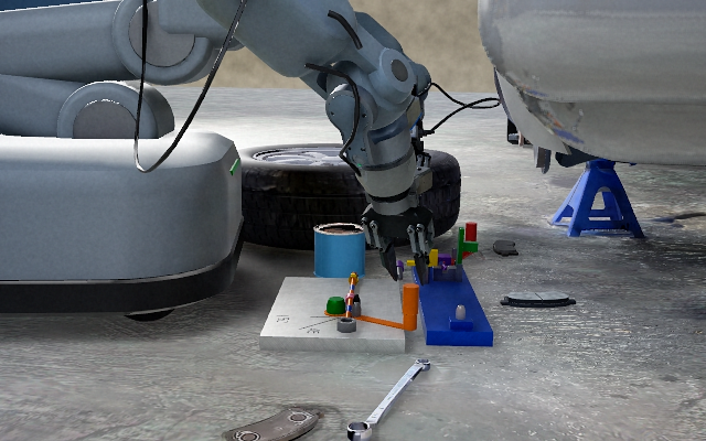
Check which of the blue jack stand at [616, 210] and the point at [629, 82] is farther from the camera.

the blue jack stand at [616, 210]

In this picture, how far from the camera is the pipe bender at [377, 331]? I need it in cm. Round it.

105cm

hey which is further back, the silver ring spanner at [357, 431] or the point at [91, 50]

the point at [91, 50]

